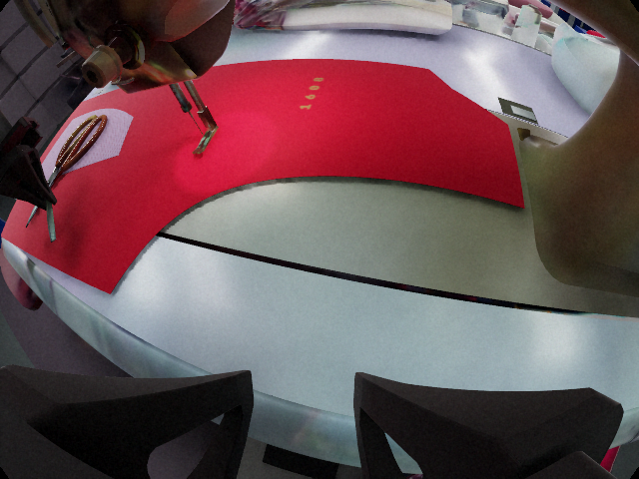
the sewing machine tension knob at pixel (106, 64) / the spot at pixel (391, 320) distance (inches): 8
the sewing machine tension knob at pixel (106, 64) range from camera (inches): 3
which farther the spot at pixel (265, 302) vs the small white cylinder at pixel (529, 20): small white cylinder at pixel (529, 20)
